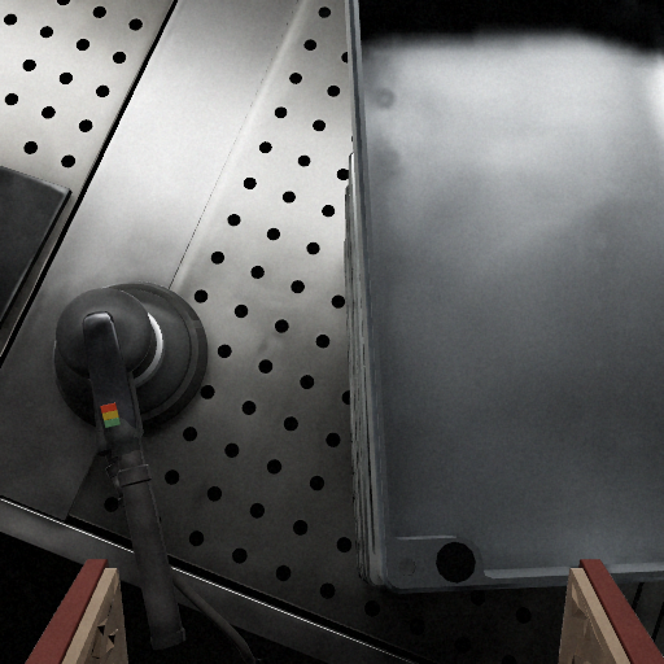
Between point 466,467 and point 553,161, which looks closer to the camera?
point 466,467

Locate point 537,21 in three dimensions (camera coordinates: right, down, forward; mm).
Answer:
(89, -134, 334)

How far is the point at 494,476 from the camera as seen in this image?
0.288 metres

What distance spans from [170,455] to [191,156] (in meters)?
0.249

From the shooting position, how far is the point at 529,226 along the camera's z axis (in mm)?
312

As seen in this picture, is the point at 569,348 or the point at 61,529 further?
the point at 61,529

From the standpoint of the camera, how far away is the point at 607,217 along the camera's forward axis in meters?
0.313

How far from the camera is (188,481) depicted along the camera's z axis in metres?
0.590

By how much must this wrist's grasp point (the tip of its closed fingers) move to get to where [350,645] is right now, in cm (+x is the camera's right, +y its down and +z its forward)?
(1.2, 17.7, 42.6)

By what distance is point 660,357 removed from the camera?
29.9cm

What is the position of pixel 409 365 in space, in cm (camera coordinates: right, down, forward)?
(3.0, 1.3, 29.8)

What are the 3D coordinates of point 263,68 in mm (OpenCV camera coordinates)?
(-59, -229, 672)

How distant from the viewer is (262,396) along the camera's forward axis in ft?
1.984

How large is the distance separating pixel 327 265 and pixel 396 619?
27.7cm

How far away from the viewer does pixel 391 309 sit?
304 mm

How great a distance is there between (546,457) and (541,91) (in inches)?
6.02

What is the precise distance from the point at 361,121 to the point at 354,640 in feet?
1.350

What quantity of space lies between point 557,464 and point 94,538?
404 millimetres

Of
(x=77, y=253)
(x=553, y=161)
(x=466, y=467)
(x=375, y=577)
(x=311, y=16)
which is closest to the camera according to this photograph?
(x=466, y=467)

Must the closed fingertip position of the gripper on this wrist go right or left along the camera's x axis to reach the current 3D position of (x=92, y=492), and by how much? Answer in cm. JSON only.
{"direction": "left", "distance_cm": 18.4}

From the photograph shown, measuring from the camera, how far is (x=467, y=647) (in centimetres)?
56.3

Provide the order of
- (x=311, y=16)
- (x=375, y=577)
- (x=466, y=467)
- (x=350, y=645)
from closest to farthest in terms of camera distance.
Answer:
(x=466, y=467), (x=375, y=577), (x=350, y=645), (x=311, y=16)

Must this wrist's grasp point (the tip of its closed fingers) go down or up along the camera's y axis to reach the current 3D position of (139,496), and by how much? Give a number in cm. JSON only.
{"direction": "down", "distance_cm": 5.9}

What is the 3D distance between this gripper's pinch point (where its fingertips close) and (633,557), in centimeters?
18.5

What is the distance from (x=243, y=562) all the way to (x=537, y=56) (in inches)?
16.19

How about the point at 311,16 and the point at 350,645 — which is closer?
the point at 350,645

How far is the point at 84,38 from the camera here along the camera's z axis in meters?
0.680
